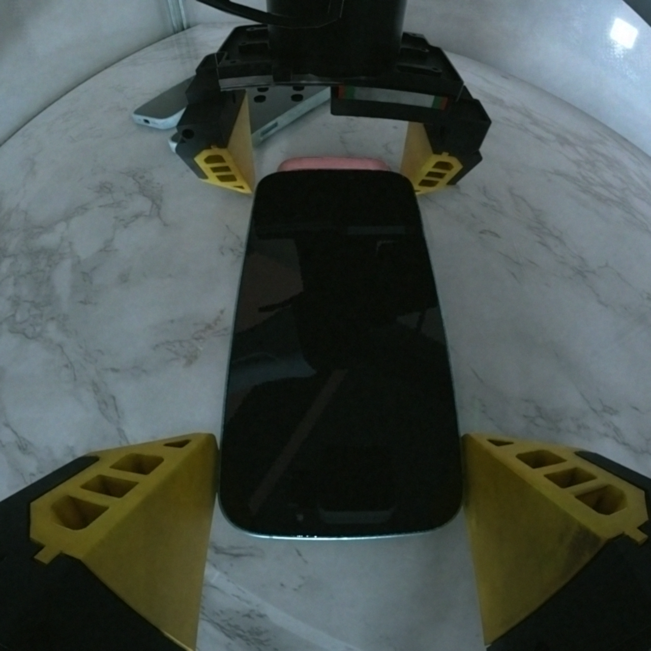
distance from camera to pixel 365,537? Round it.
8 cm.
Depth of the light blue phone case at 306,106 from the viewer? Round it.
24 cm.
In three-dimensional space, how far apart are pixel 565,442 and the light blue phone case at 306,106? Round it.
30 cm.
Please compute the straight-line distance between pixel 350,128 and pixel 477,445. Round it.
25 cm.
